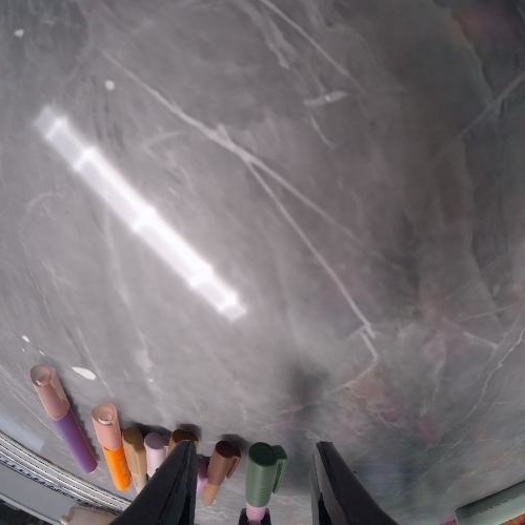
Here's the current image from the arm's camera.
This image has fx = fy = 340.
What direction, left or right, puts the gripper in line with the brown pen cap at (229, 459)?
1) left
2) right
1)
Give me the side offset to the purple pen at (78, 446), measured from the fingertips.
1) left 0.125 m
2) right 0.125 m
1)
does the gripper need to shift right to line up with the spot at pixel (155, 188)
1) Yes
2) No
2)
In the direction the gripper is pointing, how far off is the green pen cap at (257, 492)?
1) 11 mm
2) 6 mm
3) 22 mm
3)
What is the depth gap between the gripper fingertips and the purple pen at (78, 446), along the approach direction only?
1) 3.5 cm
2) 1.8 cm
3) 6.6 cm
3)
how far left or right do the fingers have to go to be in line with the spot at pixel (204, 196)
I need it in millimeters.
left 13 mm
